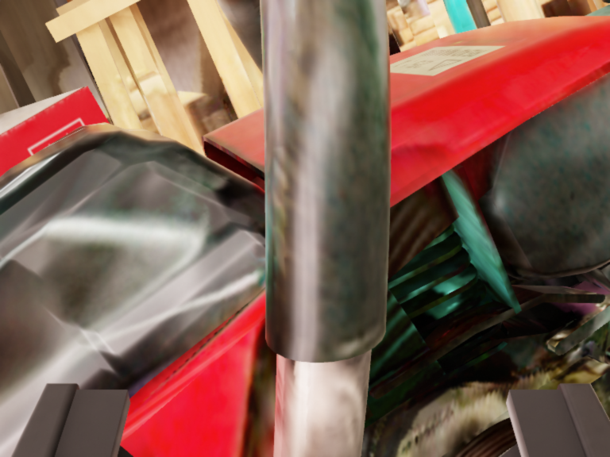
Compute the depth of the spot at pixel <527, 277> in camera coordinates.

About 22.0cm

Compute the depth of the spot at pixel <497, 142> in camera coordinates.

About 21.1cm

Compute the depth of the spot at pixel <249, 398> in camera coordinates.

About 17.1cm

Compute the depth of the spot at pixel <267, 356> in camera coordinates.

About 17.1cm

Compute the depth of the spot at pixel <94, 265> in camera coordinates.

About 16.9cm

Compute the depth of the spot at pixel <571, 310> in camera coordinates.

About 23.2cm

